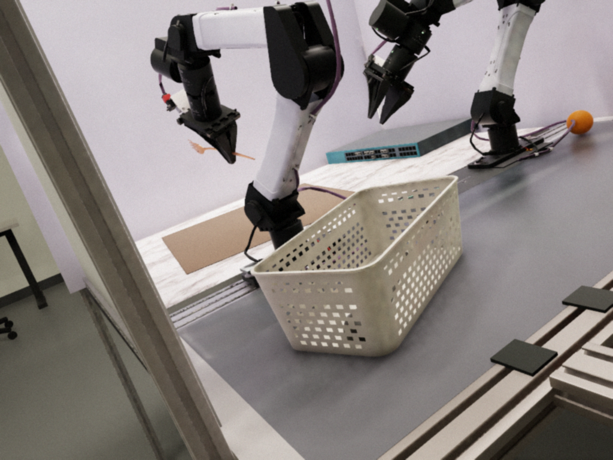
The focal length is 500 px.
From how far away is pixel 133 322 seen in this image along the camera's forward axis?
394 mm

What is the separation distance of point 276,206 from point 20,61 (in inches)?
20.99

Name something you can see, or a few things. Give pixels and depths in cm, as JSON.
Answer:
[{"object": "dark teal large box", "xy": [412, 138], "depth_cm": 154.7}, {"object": "brown rectangular mat", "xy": [190, 250], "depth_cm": 121.2}, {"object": "orange ball", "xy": [585, 124], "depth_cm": 113.3}, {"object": "white basket", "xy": [373, 291], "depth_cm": 50.3}]

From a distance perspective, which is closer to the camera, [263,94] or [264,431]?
[264,431]

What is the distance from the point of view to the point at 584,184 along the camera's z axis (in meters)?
0.845

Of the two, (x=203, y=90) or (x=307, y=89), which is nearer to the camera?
(x=307, y=89)

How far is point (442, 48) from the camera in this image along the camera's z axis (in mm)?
1603

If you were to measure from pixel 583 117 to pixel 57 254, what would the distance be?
142.8 cm

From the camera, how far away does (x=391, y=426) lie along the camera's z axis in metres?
0.428

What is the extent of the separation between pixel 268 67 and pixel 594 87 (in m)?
0.992

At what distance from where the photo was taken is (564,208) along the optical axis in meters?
0.771

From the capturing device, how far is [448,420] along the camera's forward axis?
0.425m

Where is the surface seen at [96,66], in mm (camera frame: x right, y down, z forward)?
(-613, -477, 1451)

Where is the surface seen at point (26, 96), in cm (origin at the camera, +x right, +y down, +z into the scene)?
(-19.3, -9.2, 34.4)

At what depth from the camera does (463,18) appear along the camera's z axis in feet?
4.918

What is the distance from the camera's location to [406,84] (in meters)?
1.056

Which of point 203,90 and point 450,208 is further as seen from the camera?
point 203,90

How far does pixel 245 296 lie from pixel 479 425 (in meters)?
0.491
